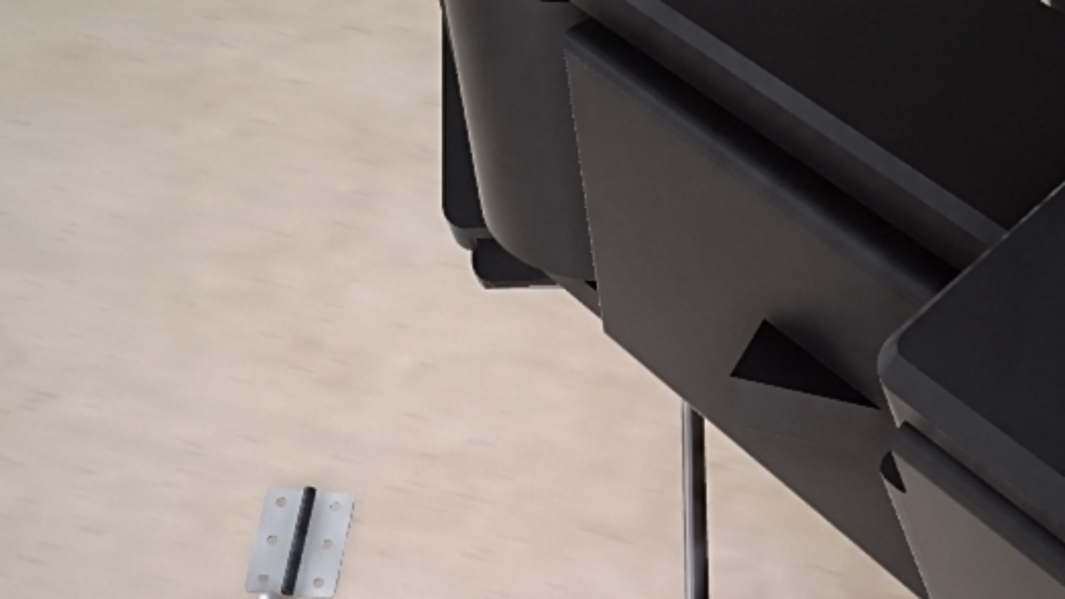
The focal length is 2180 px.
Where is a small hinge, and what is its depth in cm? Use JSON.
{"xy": [290, 577], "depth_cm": 70.1}
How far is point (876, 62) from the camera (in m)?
0.307
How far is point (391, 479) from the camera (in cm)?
71.8
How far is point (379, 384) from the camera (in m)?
0.735
